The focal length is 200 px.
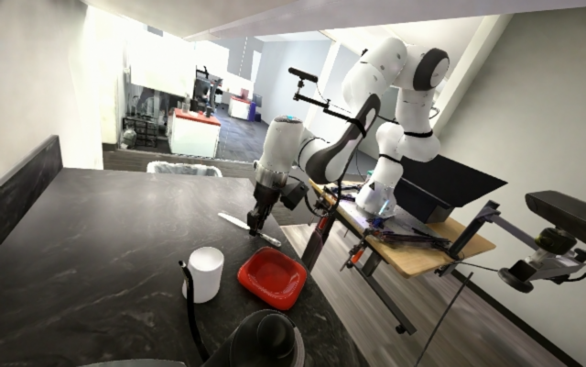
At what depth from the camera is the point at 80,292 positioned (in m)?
0.356

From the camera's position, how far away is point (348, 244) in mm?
2276

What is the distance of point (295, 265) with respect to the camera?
550 mm

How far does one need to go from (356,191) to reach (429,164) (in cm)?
40.4

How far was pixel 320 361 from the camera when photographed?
381 mm

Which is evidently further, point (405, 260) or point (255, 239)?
point (405, 260)

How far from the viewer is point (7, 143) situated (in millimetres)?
410

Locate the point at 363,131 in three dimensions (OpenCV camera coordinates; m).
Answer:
(0.170, -0.125, 0.491)

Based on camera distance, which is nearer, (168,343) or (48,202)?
(168,343)

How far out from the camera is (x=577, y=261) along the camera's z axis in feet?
1.240

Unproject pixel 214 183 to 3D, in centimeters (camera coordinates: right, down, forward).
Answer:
(-32.1, -0.2, 83.0)

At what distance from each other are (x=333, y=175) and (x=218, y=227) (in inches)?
14.86

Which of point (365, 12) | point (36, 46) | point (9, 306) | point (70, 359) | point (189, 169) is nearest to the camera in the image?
point (365, 12)

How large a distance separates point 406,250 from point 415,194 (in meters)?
0.452

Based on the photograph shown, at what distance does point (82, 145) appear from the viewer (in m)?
0.829

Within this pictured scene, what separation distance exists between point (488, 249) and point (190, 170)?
170.9 cm

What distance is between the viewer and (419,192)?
3.571ft
